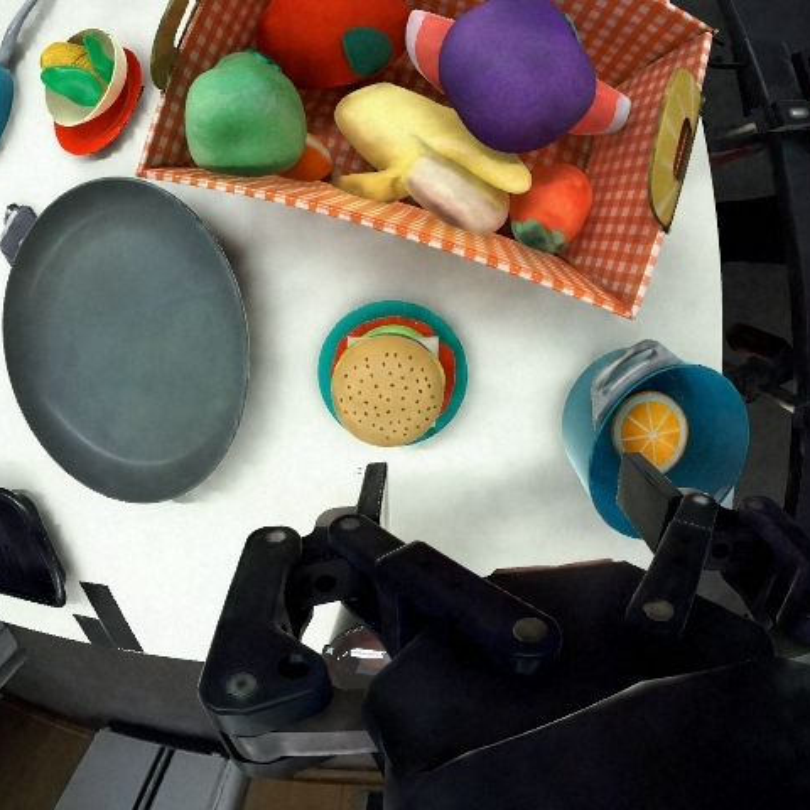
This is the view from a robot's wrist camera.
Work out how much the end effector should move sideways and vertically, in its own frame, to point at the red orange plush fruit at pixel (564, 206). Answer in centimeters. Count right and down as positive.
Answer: [+4, -11]
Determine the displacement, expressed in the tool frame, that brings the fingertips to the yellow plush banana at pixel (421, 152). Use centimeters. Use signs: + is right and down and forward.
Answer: [-3, -13, +9]
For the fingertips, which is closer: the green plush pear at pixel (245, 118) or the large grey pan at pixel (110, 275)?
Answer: green plush pear
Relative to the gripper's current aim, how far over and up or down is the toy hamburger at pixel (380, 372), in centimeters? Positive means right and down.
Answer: [-5, -2]
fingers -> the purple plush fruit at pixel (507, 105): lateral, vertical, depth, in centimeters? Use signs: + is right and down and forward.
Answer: [+0, -15, +4]
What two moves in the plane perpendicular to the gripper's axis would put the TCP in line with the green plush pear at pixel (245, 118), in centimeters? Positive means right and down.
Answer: [-11, -15]
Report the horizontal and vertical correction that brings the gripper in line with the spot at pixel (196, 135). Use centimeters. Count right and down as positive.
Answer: [-14, -14]
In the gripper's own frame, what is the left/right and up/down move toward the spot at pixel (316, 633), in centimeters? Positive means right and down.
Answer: [-13, +25]
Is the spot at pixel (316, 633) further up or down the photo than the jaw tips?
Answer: down
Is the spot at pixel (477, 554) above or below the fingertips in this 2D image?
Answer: below
